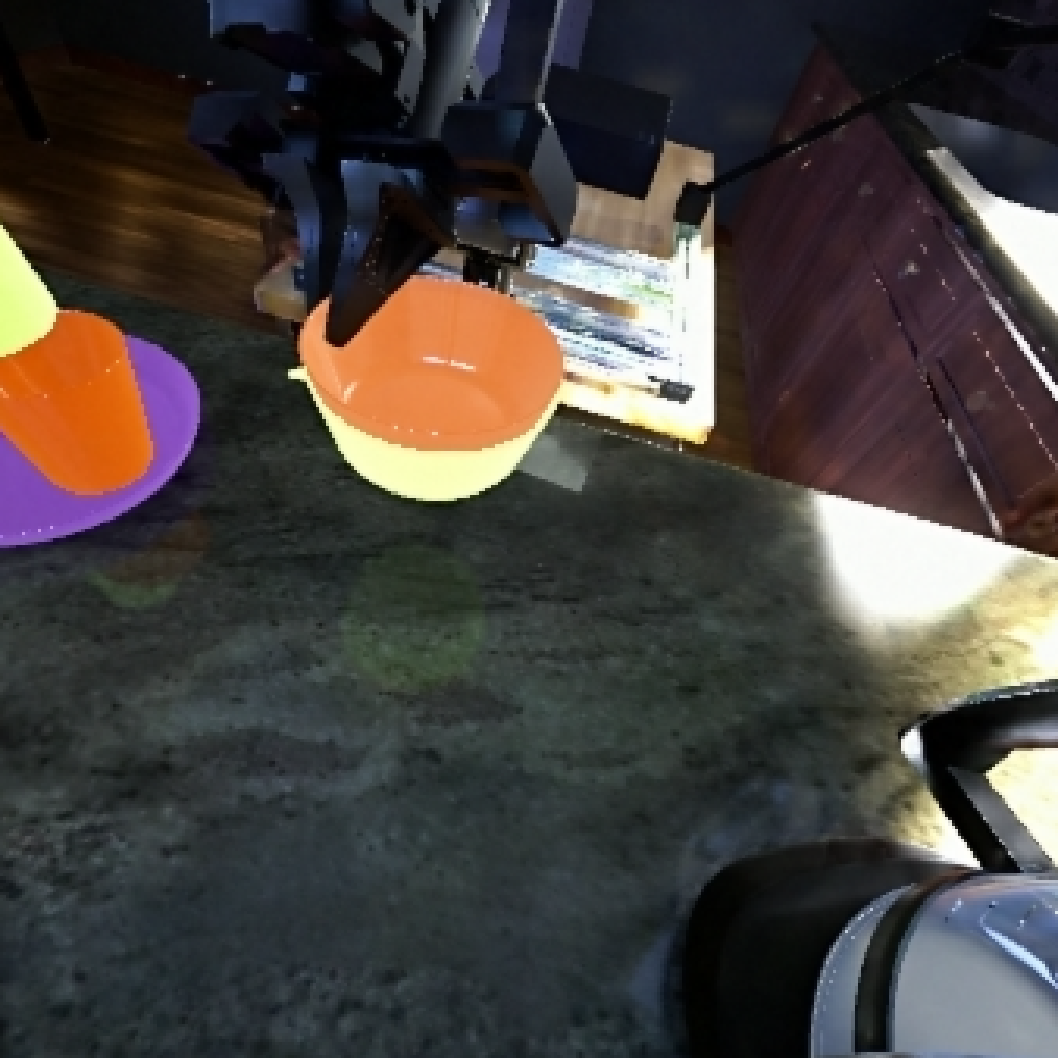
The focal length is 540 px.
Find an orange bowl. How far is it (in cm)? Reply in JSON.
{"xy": [471, 380], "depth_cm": 30.6}
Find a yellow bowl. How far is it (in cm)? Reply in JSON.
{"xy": [383, 455], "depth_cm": 22.5}
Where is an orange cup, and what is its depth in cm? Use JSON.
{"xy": [98, 452], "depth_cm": 29.9}
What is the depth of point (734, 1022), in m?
0.207
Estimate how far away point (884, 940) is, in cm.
18.8
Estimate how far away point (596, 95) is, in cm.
108.8
